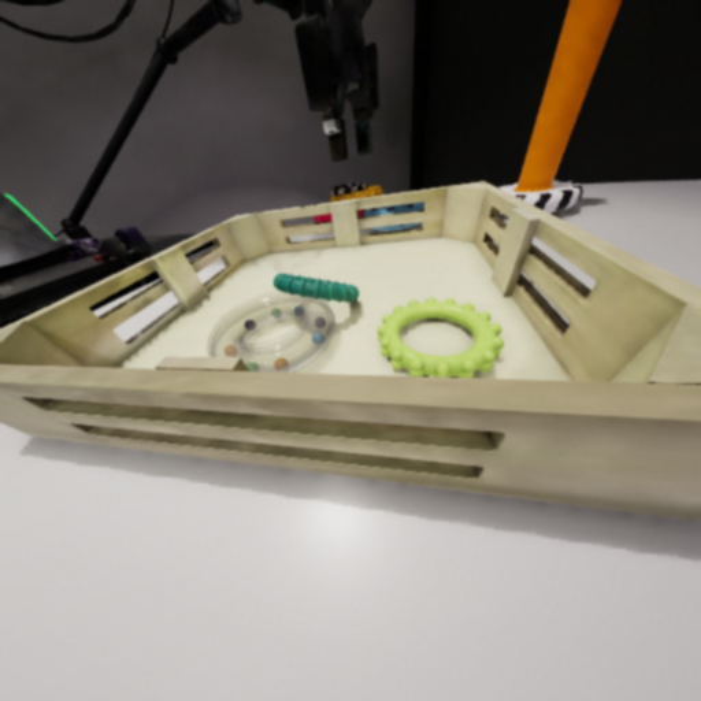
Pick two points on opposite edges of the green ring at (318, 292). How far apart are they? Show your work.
True size ≈ 6.0 cm
Edges: (273, 282), (358, 295)
Apparent size = √((358 - 273)² + (295 - 282)²) = 86 px
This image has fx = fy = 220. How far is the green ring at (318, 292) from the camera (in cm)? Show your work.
Depth = focal length · true size / apparent size = 220 · 6.0 / 86 = 15.3 cm
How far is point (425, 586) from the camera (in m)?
0.066
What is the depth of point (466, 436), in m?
0.062
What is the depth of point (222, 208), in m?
1.212
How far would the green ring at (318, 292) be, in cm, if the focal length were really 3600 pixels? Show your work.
Depth = focal length · true size / apparent size = 3600 · 6.0 / 86 = 251.2 cm
